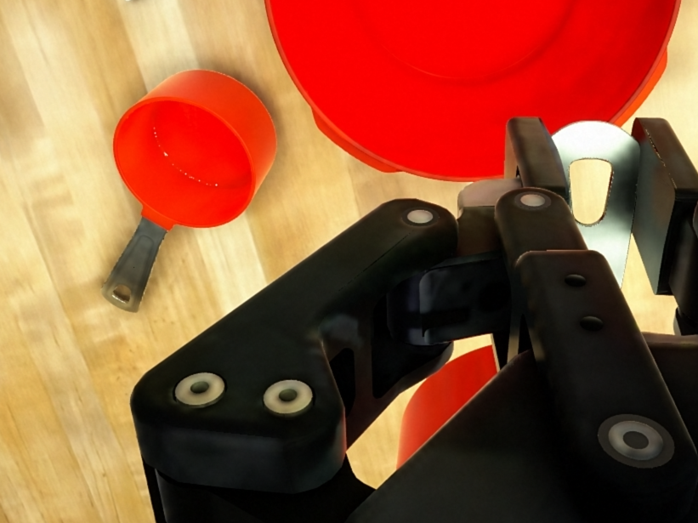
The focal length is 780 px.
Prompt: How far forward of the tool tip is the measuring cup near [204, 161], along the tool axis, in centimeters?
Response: 16.4 centimeters along the approach axis.

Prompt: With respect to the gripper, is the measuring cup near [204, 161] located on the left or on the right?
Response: I'd say left.

